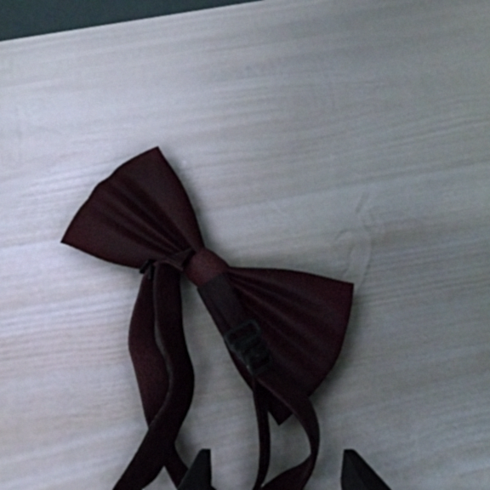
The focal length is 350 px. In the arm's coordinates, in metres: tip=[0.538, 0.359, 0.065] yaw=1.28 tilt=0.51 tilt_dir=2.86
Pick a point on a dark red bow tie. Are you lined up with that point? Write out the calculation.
Dark red bow tie: at (301, 327)
Spot straight below the gripper: (269, 429)
Gap right in the image ≈ 0.012 m
Gap up in the image ≈ 0.040 m
Image right, in the arm's axes = (cos(yaw), sin(yaw)) = (cos(1.28), sin(1.28)) = (0.287, 0.958)
Image up, in the arm's axes = (-sin(yaw), cos(yaw)) = (-0.958, 0.287)
Move = gap right × image right + gap up × image up = 0.012 × (0.287, 0.958) + 0.040 × (-0.958, 0.287) = (-0.035, 0.023) m
Target = tip + move = (0.538, 0.359) + (-0.035, 0.023) = (0.503, 0.382) m
Length of the move = √((-0.035)² + 0.023²) = 0.042 m
Lined up (within 0.02 m)? 0.042 ≥ 0.02, so no
